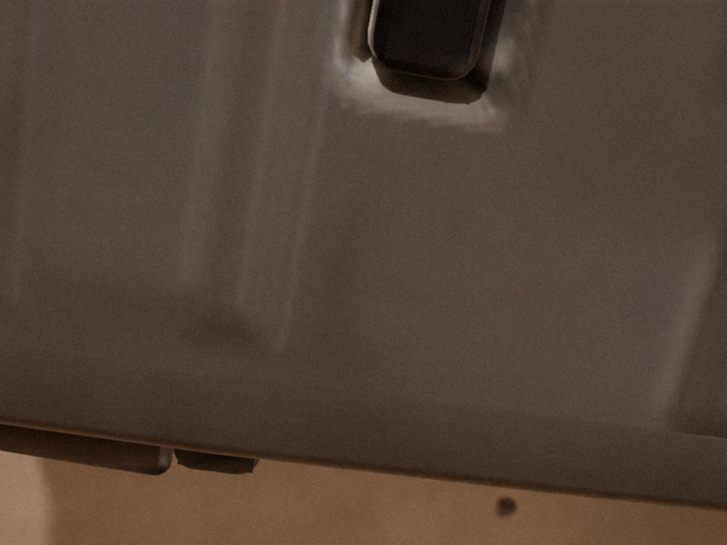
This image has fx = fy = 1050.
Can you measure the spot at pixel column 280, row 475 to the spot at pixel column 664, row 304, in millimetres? approx. 178 mm
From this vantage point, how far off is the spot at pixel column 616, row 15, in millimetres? approx. 125 mm
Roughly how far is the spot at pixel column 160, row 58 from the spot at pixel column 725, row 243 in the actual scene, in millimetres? approx. 75 mm
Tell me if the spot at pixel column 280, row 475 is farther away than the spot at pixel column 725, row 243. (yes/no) yes
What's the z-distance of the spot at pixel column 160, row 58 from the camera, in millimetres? approx. 121 mm
